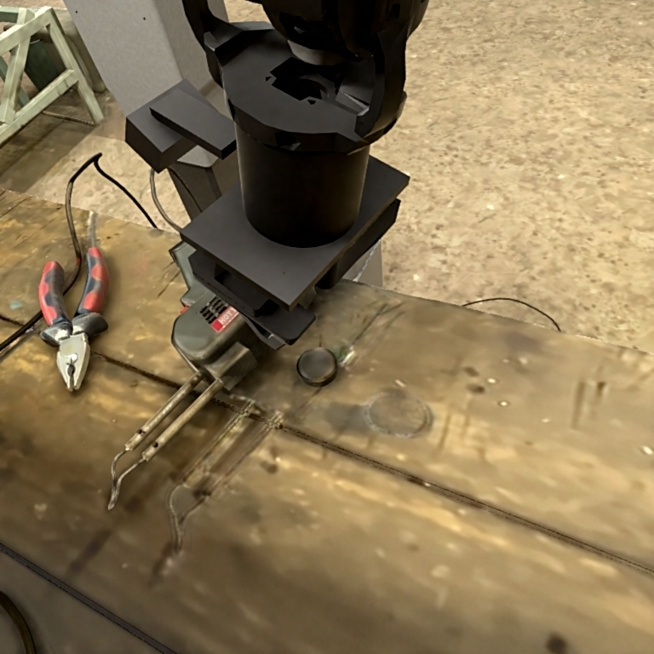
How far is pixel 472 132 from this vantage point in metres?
1.978

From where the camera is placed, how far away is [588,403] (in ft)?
1.130

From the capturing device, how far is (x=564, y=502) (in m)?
0.309

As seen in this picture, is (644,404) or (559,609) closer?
(559,609)

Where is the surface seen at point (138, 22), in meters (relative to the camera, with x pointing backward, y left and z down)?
(-0.703, 0.270, -0.436)

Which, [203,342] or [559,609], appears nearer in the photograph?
[559,609]

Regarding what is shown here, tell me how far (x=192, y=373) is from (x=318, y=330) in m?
0.109

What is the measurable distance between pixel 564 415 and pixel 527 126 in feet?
6.343

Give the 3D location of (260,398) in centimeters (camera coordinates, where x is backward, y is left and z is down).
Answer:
(-38.1, 5.2, 5.5)

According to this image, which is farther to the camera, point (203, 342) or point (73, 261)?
point (73, 261)

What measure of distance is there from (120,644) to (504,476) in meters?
0.259

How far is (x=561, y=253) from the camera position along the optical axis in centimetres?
155.3

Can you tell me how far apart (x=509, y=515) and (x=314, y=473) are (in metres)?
0.129

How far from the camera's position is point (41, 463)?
373 mm

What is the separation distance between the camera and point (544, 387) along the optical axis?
35.6cm

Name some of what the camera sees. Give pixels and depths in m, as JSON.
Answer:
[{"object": "dark grey round cap", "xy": [312, 370], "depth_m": 0.376}, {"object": "grey soldering gun", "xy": [218, 352], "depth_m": 0.355}]

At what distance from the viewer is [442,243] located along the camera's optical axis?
64.76 inches

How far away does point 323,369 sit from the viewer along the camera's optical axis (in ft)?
1.231
